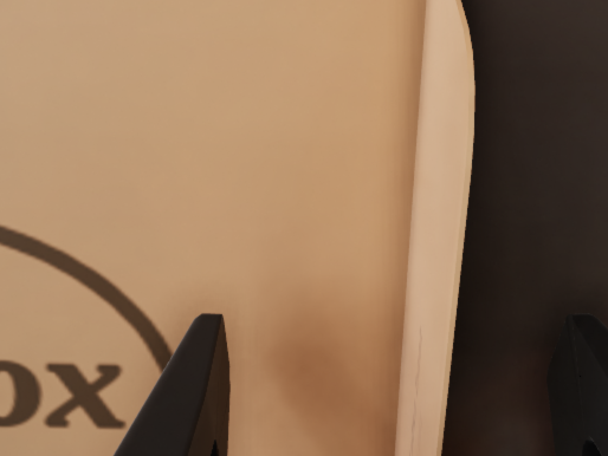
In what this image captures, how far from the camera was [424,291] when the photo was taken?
86 millimetres

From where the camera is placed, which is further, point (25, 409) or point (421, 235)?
point (25, 409)

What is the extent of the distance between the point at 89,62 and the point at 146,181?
0.054ft

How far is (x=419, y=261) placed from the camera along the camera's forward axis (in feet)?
0.302

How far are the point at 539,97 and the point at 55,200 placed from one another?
6.4cm

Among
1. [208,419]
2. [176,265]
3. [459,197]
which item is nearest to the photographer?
[459,197]

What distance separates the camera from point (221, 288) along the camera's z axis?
110mm

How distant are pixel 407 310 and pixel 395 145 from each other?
0.023 m

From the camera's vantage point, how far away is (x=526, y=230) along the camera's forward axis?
10.7 cm

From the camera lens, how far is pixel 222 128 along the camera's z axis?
3.91 inches

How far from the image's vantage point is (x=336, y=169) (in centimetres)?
10.1

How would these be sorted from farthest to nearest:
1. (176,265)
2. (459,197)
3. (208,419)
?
1. (176,265)
2. (208,419)
3. (459,197)

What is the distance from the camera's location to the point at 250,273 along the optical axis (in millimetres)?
109

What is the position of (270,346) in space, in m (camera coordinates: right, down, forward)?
(-0.005, 0.017, 0.114)

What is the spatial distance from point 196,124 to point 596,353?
55 mm

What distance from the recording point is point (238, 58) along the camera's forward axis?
0.095 meters

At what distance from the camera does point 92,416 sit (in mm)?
120

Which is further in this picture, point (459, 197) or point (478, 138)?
point (478, 138)

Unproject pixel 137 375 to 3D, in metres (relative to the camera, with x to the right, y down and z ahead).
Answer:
(-0.024, 0.022, 0.117)

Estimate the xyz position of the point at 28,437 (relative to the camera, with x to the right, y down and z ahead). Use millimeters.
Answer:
(-43, 32, 123)

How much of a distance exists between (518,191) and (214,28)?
0.146 ft
